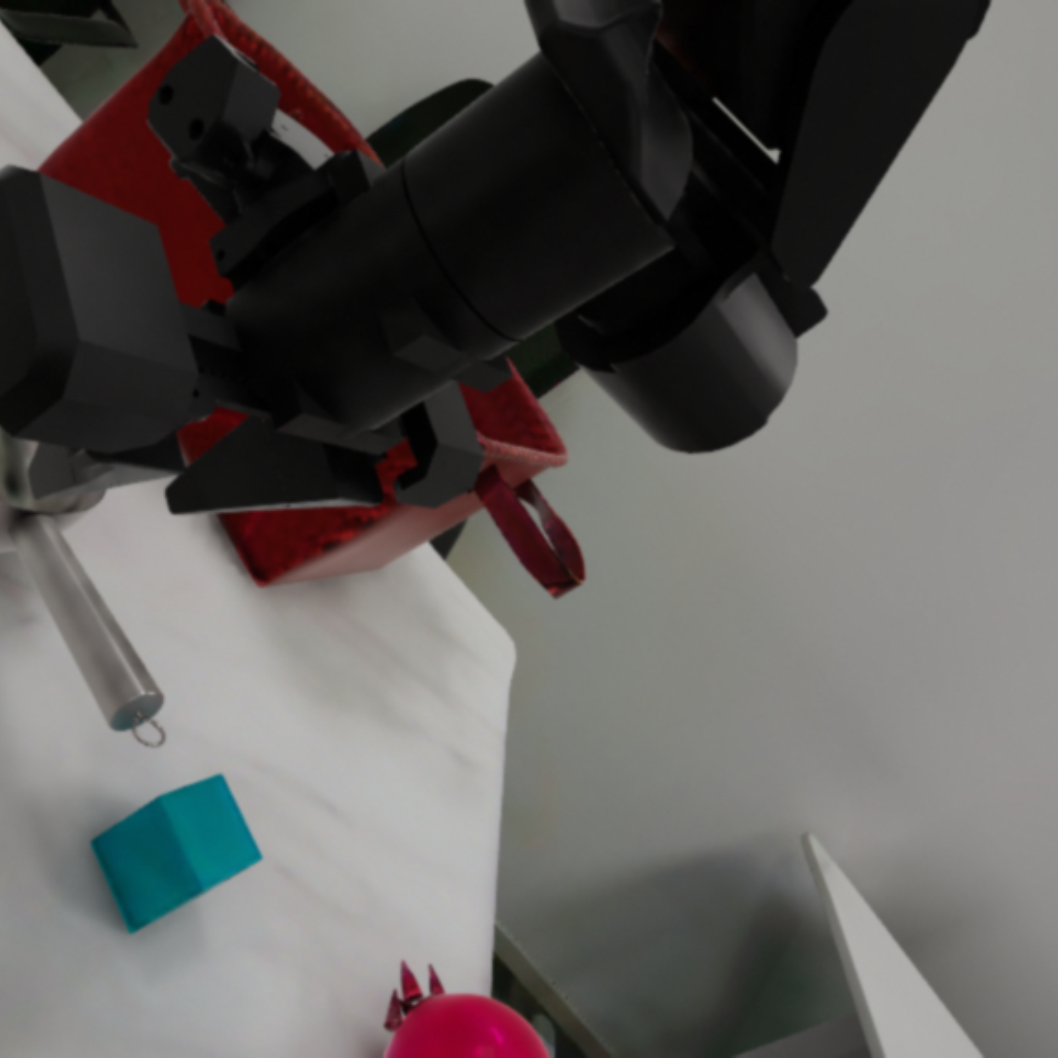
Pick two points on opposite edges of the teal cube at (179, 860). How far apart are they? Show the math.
Real size ≈ 4.0 cm
Edge pixels: (148, 802), (199, 896)
Size in pixels = √((199 − 148)² + (896 − 802)²) = 107 px
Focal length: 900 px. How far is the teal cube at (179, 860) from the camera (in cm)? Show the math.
Distance = focal length × real size / size in pixels = 900 × 4.0 / 107 = 33.6 cm
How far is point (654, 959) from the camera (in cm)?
189.1
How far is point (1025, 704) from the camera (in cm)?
158.2
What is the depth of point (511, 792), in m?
1.797
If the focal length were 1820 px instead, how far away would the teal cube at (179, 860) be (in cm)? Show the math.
Distance = focal length × real size / size in pixels = 1820 × 4.0 / 107 = 68.0 cm
